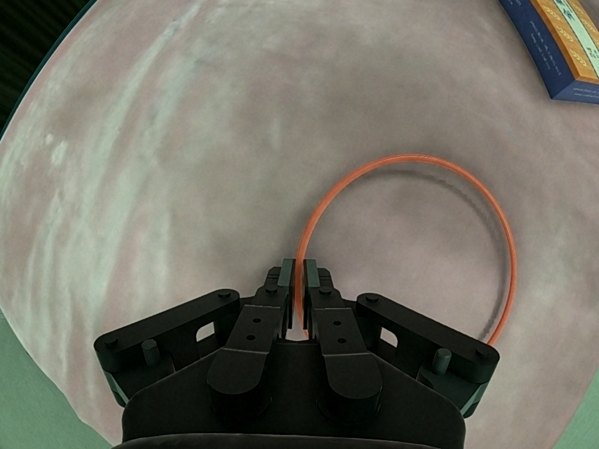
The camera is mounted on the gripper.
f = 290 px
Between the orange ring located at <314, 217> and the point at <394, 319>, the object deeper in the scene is the orange ring located at <314, 217>.
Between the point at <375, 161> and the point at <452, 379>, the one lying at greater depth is the point at <375, 161>.
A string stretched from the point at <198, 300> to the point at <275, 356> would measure 4.2 centimetres.
